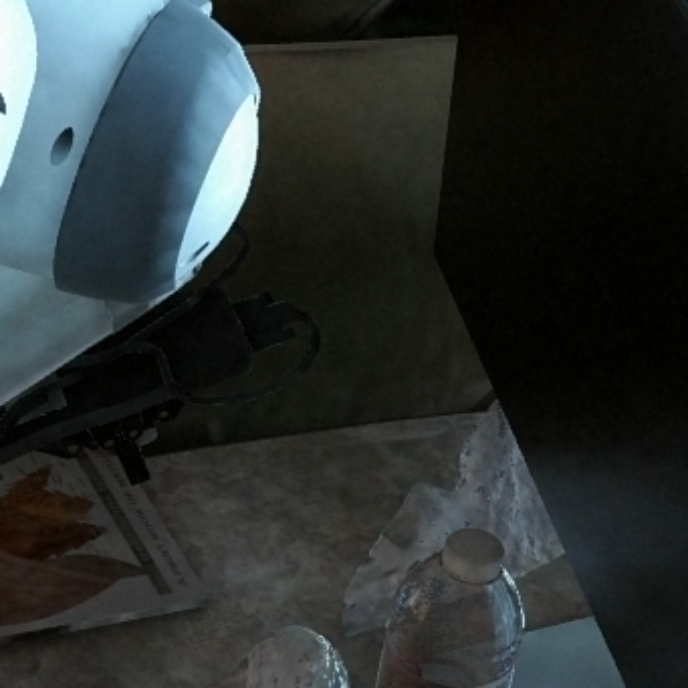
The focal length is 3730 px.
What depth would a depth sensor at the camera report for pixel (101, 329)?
about 5 feet
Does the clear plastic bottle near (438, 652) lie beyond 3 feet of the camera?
yep
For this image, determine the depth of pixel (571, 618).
about 7 feet
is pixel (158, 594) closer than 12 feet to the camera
yep
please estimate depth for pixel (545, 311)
about 6 feet
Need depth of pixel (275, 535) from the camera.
about 7 feet
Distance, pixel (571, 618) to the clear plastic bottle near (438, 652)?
about 1 foot
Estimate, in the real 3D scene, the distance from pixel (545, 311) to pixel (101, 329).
about 1 foot
